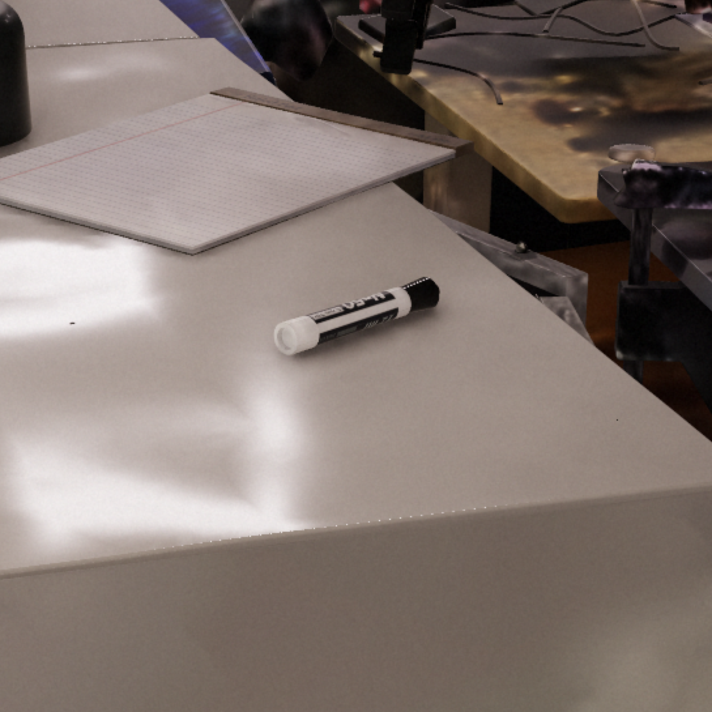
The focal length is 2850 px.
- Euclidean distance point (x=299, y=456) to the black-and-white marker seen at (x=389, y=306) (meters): 0.20
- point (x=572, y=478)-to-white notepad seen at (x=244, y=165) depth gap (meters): 0.47
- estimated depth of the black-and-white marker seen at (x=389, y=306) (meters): 1.61
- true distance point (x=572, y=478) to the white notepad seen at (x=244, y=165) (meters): 0.54
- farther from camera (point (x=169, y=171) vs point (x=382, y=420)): point (x=169, y=171)
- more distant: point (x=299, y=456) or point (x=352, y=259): point (x=352, y=259)
